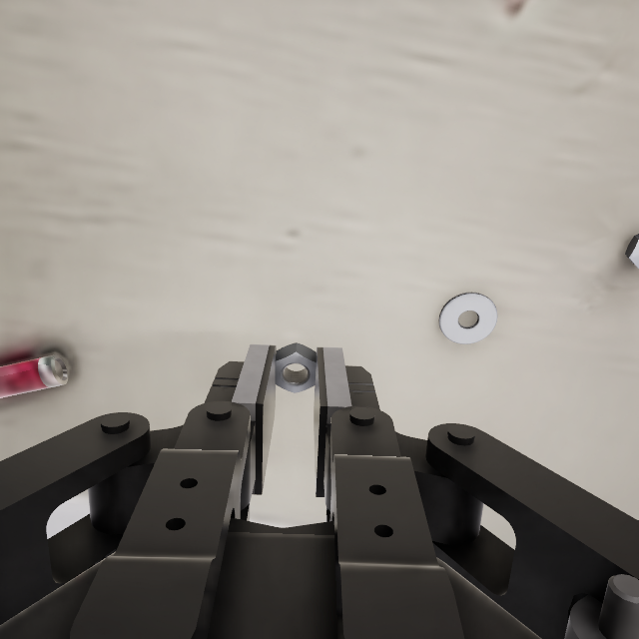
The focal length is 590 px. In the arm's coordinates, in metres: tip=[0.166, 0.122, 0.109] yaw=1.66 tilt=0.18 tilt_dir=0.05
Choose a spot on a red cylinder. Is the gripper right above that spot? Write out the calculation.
Red cylinder: pixel (26, 381)
Where the gripper would land: (302, 291)
Error right in the image: about -0.098 m
Error up in the image: about -0.035 m
Image right, in the arm's axes = (cos(yaw), sin(yaw)) = (cos(1.66), sin(1.66)) = (-0.089, 0.996)
Image up, in the arm's axes = (-sin(yaw), cos(yaw)) = (-0.996, -0.089)
Move = error right * image right + error up * image up = -0.098 * (-0.089, 0.996) + (-0.035) * (-0.996, -0.089) = (0.044, -0.094) m
Target = tip + move = (0.166, 0.122) + (0.044, -0.094) = (0.210, 0.028) m
Distance to move = sqrt(0.044^2 + (-0.094)^2) = 0.104 m
Lined up (within 0.02 m)? 0.104 >= 0.02, so no
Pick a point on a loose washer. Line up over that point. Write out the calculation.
Loose washer: pixel (483, 323)
Where the gripper would land: (302, 291)
Error right in the image: about 0.063 m
Error up in the image: about -0.009 m
Image right, in the arm's axes = (cos(yaw), sin(yaw)) = (cos(1.66), sin(1.66)) = (-0.089, 0.996)
Image up, in the arm's axes = (-sin(yaw), cos(yaw)) = (-0.996, -0.089)
Move = error right * image right + error up * image up = 0.063 * (-0.089, 0.996) + (-0.009) * (-0.996, -0.089) = (0.003, 0.064) m
Target = tip + move = (0.166, 0.122) + (0.003, 0.064) = (0.169, 0.186) m
Distance to move = sqrt(0.003^2 + 0.064^2) = 0.064 m
Lined up before moving (within 0.02 m)? 0.064 >= 0.02, so no
